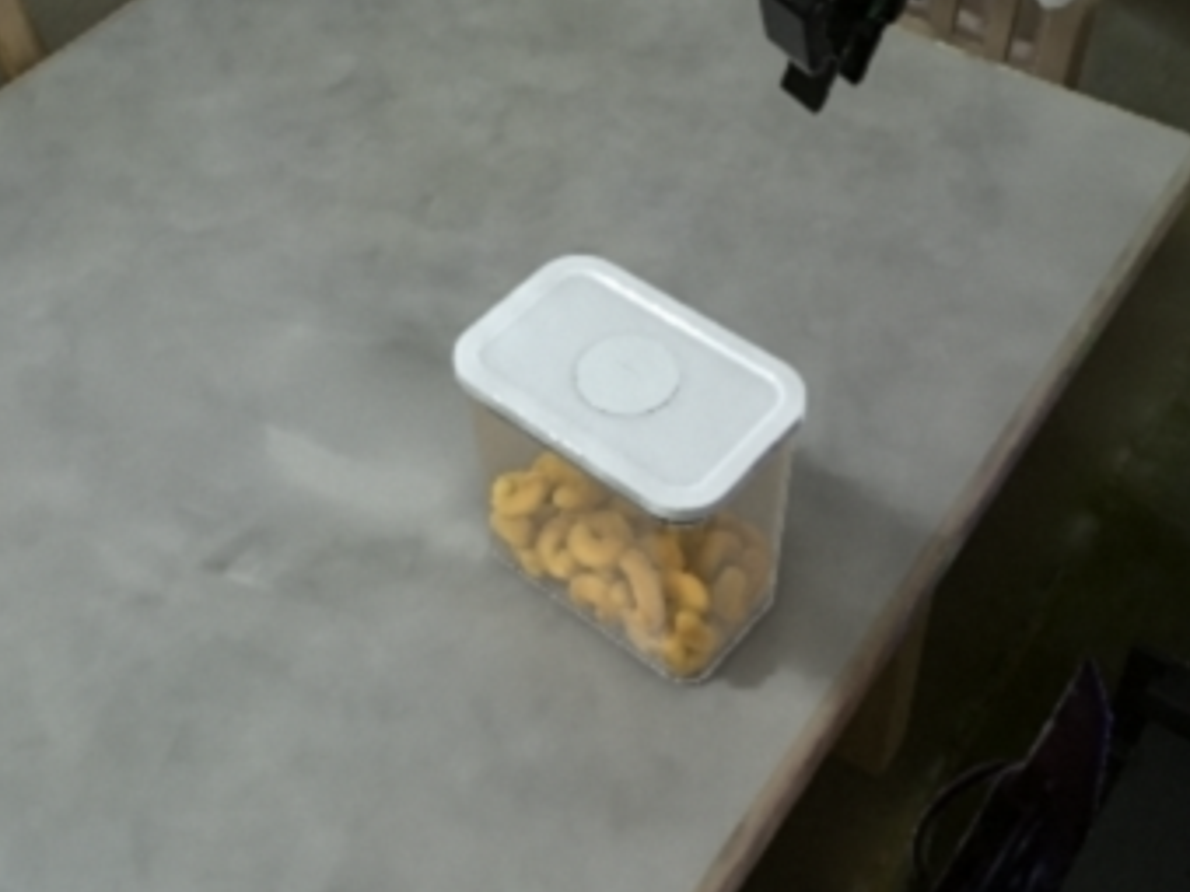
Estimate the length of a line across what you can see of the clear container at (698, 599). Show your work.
Physical span ≈ 15.4 cm
Edges: (490, 526), (776, 563)
Span in pixels = √((776 - 490)² + (563 - 526)²) = 288 px
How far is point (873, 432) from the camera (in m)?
0.998
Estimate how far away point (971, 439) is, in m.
0.993
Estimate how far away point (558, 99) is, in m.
1.224
